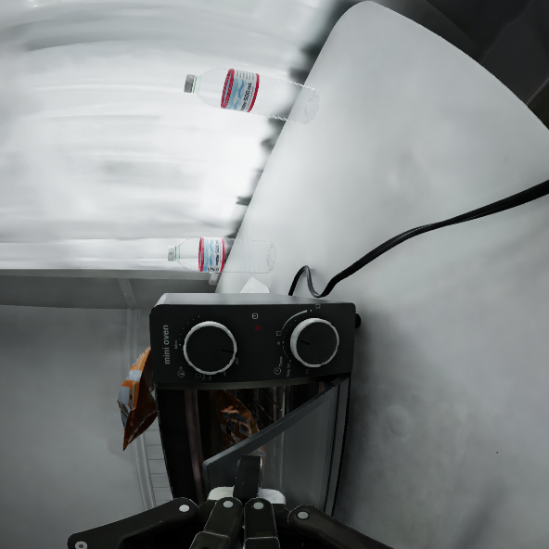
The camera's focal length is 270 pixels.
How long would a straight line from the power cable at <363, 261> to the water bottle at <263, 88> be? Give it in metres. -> The distance is about 0.274 metres.
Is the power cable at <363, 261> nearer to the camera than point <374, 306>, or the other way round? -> I'd say the power cable at <363, 261>.
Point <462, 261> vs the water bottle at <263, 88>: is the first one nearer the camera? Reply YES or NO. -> YES.
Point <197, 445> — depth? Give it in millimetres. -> It's roughly 304 millimetres from the lens.
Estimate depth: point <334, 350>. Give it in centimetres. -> Roughly 22.7 centimetres.
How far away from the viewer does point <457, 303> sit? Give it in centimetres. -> The depth is 16.7 centimetres.
